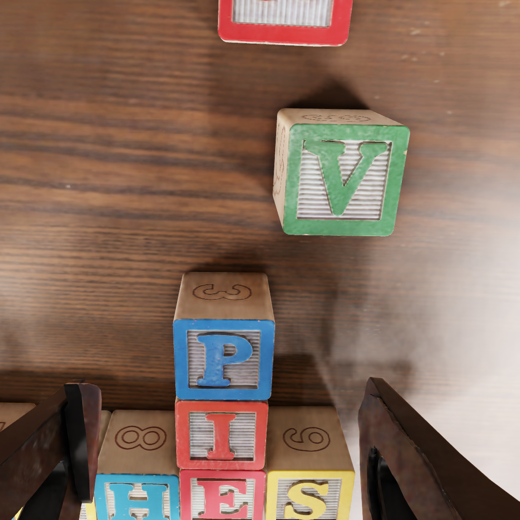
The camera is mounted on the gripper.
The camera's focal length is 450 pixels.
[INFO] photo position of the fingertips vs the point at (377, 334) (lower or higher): Lower.
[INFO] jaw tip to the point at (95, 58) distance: 10.3 cm.
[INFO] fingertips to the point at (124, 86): 3.1 cm to the left; 5.9 cm up; 6.7 cm forward.
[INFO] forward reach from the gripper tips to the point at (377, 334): 6.8 cm.
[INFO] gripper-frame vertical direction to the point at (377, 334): Down.
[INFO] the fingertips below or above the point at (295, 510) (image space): Above.
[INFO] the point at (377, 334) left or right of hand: Right.
